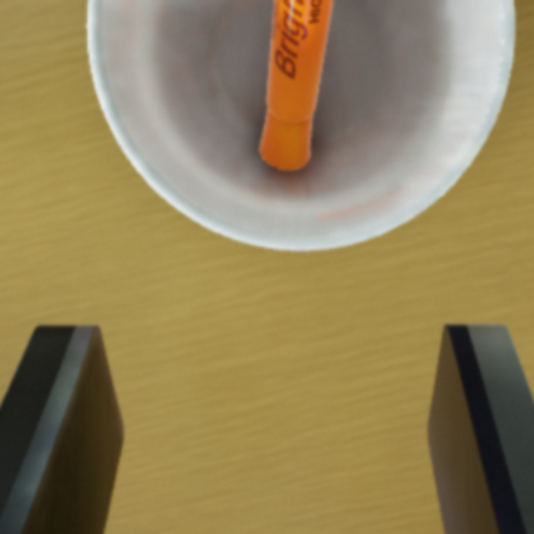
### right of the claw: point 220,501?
No

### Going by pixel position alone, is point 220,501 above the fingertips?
No

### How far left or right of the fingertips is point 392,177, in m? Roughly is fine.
0.03 metres to the right

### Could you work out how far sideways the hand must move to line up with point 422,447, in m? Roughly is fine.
0.06 metres to the right

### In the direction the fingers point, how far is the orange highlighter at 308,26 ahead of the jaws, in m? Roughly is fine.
Around 0.15 metres

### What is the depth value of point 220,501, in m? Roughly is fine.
Around 0.32 metres

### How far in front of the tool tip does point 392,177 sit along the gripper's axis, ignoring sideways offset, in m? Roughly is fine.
Around 0.14 metres

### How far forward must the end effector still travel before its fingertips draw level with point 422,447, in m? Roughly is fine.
Around 0.14 metres

